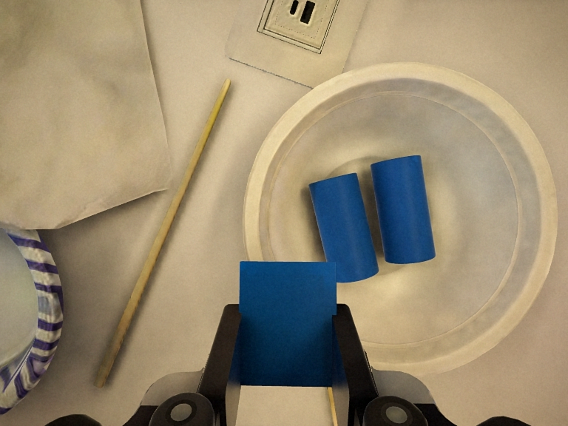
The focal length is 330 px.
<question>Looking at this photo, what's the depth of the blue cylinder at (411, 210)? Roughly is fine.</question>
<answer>Approximately 7 inches</answer>
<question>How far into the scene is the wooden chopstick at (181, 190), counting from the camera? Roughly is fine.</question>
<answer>Approximately 8 inches</answer>
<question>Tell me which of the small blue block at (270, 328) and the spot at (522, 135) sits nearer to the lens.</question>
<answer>The small blue block at (270, 328)</answer>
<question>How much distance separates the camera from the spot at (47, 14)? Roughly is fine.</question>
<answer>Approximately 8 inches</answer>
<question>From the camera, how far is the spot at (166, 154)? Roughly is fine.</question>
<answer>Approximately 9 inches</answer>
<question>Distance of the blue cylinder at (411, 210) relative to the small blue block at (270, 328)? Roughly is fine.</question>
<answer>Approximately 5 inches</answer>
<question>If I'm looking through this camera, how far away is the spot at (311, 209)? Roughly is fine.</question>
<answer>Approximately 8 inches</answer>
